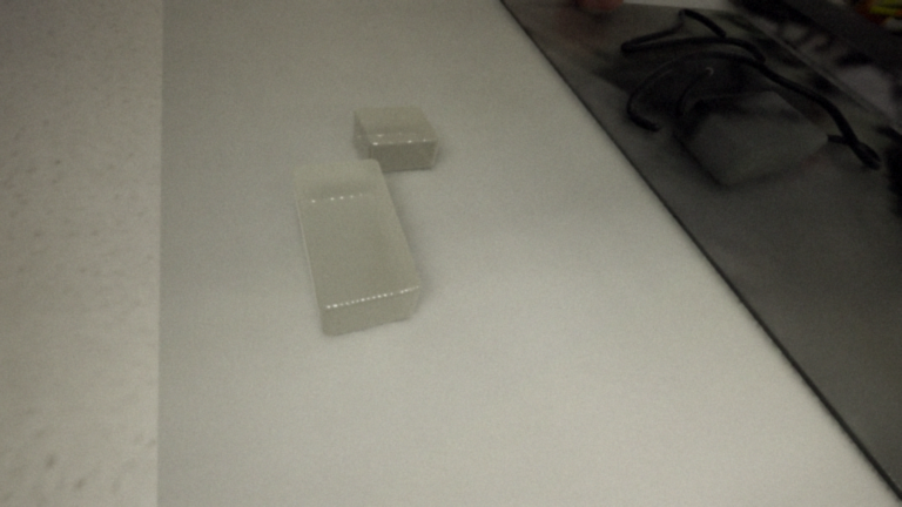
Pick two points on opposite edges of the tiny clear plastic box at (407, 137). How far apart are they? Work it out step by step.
True span ≈ 4.2 cm
Opposite edges: (353, 139), (439, 136)
Span in pixels = √((439 − 353)² + (139 − 136)²) = 86 px
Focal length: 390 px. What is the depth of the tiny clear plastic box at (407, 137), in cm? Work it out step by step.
Distance = focal length × true span / span in pixels = 390 × 4.2 / 86 = 19.0 cm
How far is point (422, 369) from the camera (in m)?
0.138
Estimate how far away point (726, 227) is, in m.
0.217
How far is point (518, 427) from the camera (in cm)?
13.4
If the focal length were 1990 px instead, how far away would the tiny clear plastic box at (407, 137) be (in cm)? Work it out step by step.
Distance = focal length × true span / span in pixels = 1990 × 4.2 / 86 = 97.2 cm
